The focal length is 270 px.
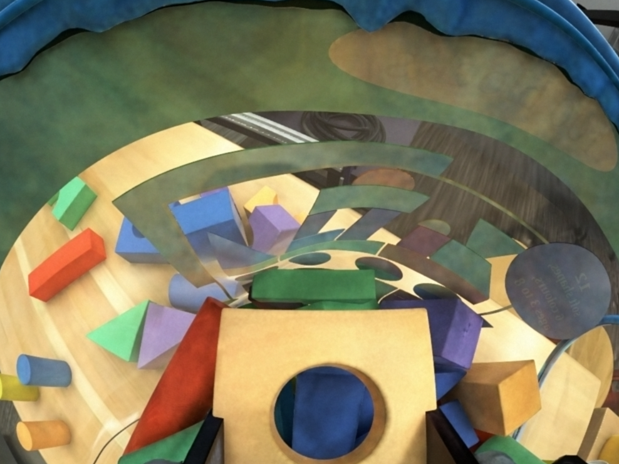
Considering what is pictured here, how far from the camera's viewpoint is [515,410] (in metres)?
0.101

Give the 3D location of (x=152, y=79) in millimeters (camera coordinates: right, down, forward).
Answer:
(-29, -28, 39)

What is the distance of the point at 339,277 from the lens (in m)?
0.159

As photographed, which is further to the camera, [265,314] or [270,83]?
[265,314]

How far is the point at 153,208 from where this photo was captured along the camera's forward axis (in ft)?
0.245

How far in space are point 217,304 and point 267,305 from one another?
47mm

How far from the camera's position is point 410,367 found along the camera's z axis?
0.079m

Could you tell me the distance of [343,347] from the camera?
8.3 cm

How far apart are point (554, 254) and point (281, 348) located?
0.119 meters

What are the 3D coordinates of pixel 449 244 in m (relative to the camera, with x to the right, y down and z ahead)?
(0.070, 0.006, 0.124)

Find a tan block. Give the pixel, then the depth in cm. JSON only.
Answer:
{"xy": [285, 346], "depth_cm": 8.3}

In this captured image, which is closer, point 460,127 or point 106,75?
point 106,75

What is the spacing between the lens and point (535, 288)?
98 millimetres

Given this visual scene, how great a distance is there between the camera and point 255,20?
0.106ft

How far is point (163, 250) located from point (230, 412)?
2.60 inches

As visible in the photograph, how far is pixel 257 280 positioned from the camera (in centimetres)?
15.9

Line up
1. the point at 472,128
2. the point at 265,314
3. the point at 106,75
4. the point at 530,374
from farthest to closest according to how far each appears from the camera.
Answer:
the point at 530,374 → the point at 265,314 → the point at 472,128 → the point at 106,75

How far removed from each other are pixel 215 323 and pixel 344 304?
0.272 feet
